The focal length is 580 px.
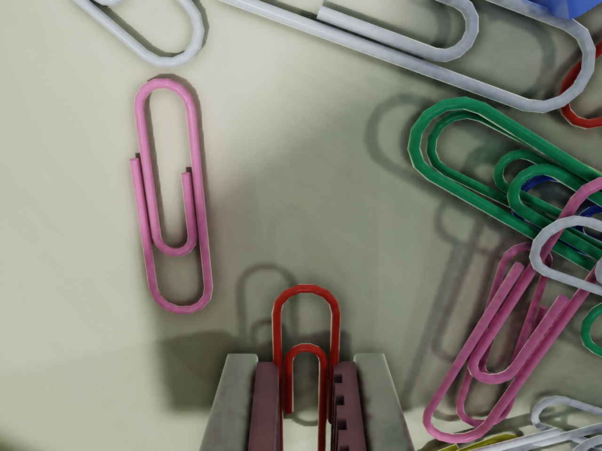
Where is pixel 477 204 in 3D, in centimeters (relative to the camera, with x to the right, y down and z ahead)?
(2.2, -0.3, 7.0)

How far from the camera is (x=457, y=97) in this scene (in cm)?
6.4

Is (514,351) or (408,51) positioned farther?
(514,351)

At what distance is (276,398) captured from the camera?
0.073 m

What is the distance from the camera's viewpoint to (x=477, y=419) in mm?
93

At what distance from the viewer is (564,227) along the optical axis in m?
0.064

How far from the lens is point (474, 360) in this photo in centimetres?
8.1

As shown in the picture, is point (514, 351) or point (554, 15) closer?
point (554, 15)

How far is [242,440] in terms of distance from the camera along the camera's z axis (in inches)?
2.60

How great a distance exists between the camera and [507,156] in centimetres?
7.0

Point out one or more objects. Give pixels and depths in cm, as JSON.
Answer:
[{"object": "pink paper clip", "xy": [186, 98], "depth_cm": 6.9}, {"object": "green paper clip", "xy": [426, 115], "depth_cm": 6.5}, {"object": "white paper clip", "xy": [314, 27], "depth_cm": 6.5}, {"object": "red paper clip", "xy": [336, 338], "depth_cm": 7.7}]

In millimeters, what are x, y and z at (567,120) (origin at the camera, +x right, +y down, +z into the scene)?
(33, -13, 71)

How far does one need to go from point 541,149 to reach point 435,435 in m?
0.049

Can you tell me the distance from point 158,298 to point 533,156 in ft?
0.174

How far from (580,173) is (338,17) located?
0.034m

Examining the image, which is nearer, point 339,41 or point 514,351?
point 339,41

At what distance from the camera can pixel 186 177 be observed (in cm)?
7.3
